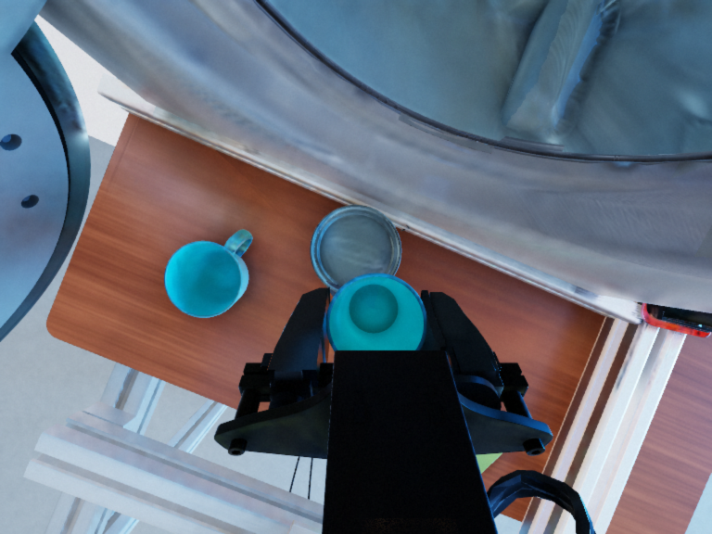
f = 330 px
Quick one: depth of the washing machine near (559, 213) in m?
0.178 metres
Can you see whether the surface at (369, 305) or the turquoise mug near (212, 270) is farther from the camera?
the turquoise mug near (212, 270)
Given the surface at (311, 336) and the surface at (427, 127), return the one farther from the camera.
the surface at (427, 127)
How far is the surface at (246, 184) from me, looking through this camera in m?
0.289 metres
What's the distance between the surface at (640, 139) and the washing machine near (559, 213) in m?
0.044 metres
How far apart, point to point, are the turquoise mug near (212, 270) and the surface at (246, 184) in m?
0.080 metres
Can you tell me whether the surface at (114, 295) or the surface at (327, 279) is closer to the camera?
the surface at (327, 279)
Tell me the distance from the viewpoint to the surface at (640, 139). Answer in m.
0.149 metres
